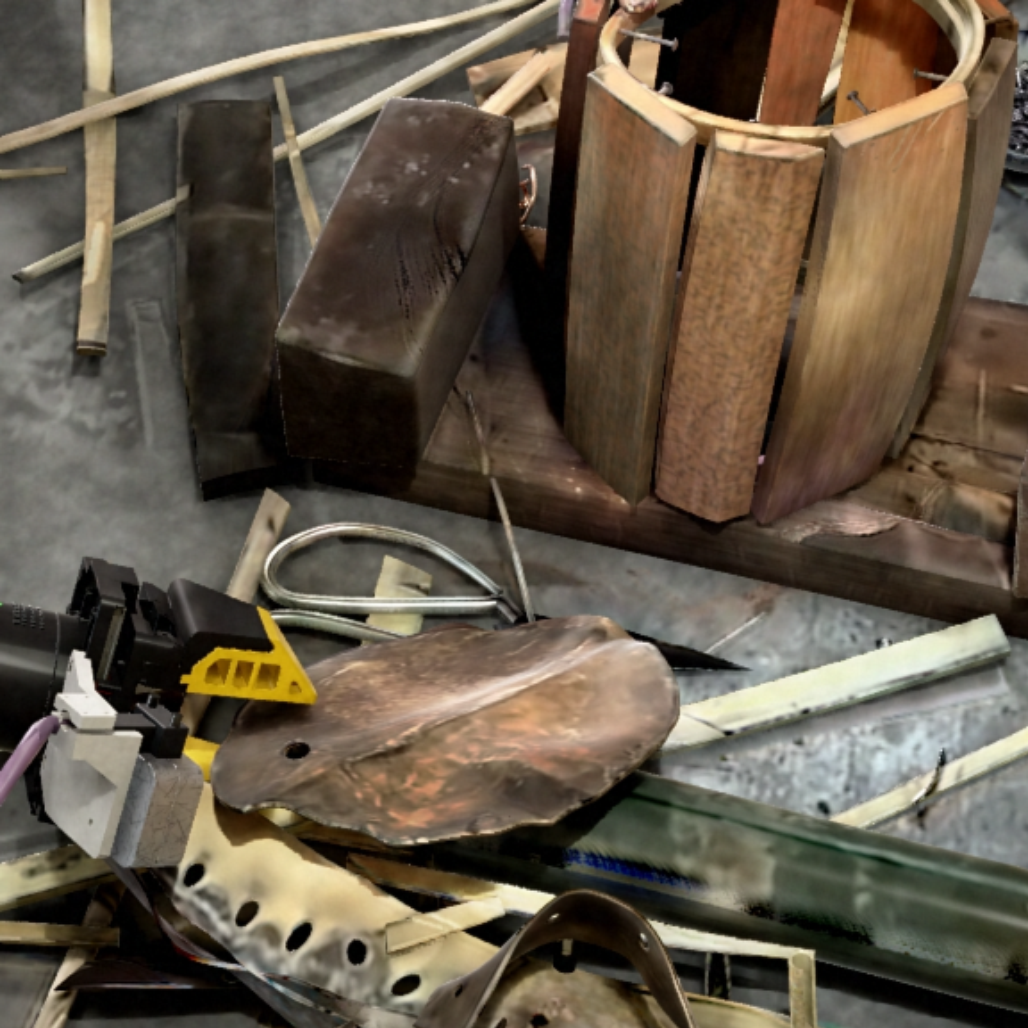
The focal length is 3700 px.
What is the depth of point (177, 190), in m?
1.707
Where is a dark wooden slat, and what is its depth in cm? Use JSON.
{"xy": [222, 161], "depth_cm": 171.4}
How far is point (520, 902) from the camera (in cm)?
142.3
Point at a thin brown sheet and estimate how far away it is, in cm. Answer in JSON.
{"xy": [381, 709], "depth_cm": 147.6}
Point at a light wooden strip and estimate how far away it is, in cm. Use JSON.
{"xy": [104, 218], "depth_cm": 170.1}
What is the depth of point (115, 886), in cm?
146.9
